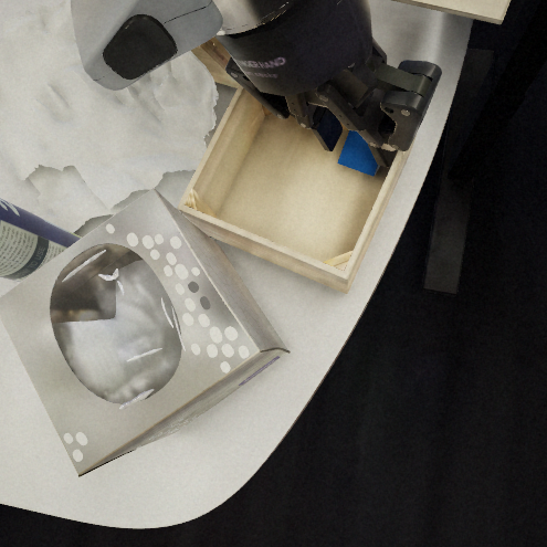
If you measured straight from the grey tissue box at pixel <101, 344> to the surface at <133, 505> with a ruler, what would you get (cm)? Reply in plain English.
I get 18.0 cm.
What is the distance between the camera and the surface at <532, 444> (cm)? Reply in plain English.
Approximately 96.9 cm.
Of the two, the grey tissue box at pixel <101, 344> and the surface at <246, 405>, which is closest to the camera? Reply in plain English.
Should be the grey tissue box at pixel <101, 344>.
Report the depth value at the surface at <133, 505>. Answer in cm. Reply in plain English.
34.4 cm from the camera.
How far is the surface at <449, 238> from me, looking through this camera (cm)? Reply in plain English.
I'd estimate 100.0 cm.
Measured from the camera, is the surface at <240, 307> farther than the surface at <224, 179>?
Nope.
The surface at <147, 106> and the surface at <449, 238>: distance (cm)? Reply in plain English.
Around 79.3 cm.
